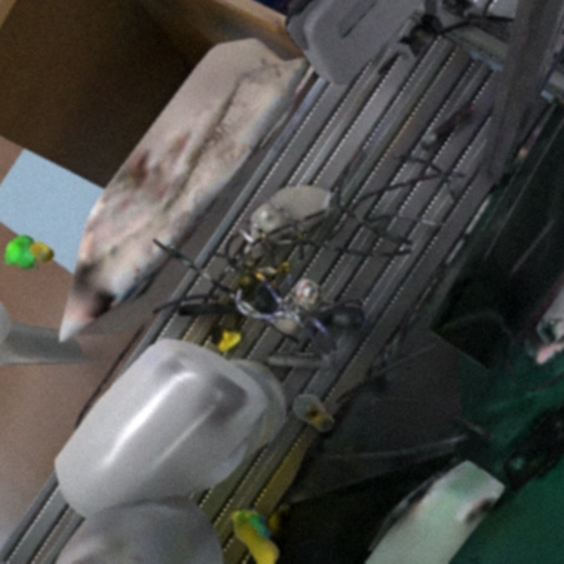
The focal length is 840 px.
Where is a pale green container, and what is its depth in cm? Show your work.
Position in the image: (420, 532)
Endpoints: (409, 504), (461, 545)
Size in the image = sqrt((461 - 409)^2 + (545 - 504)^2) = 66 px
Actual size ≈ 7.8 cm
Distance = focal length * actual size / size in the image = 840 * 7.8 / 66 = 99.3 cm
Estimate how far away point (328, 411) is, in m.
1.100
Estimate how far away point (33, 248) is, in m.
1.119
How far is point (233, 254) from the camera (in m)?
1.144
